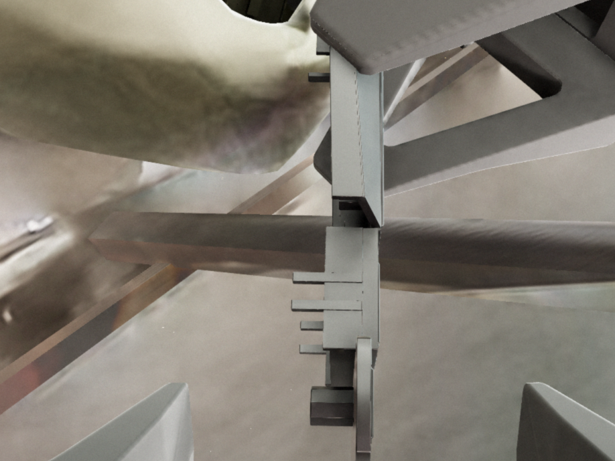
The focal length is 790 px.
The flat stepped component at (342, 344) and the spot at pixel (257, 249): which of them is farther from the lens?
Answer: The spot at pixel (257, 249), I'd say.
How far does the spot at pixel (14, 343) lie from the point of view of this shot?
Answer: I'd estimate 30.9in.
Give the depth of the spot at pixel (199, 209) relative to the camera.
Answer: Roughly 37.1in.
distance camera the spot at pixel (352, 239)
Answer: Close to 5.0in.
